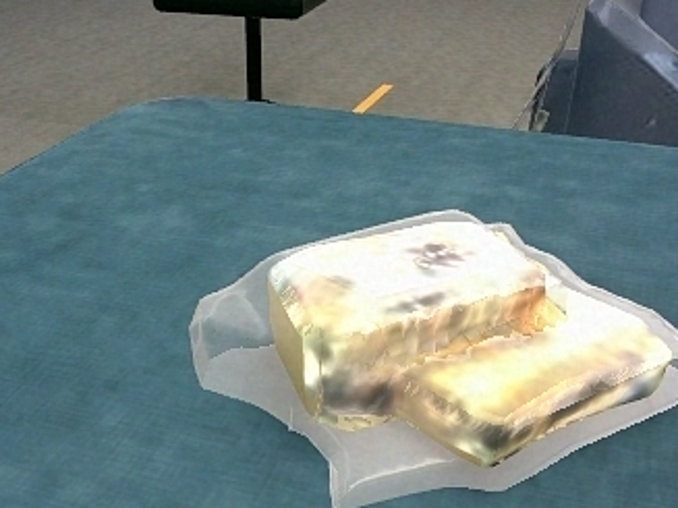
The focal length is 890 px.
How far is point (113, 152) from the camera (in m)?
0.492
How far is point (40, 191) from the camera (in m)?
0.443
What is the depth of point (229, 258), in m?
0.376
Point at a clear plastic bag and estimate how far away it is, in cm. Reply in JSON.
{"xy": [341, 324], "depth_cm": 24.9}
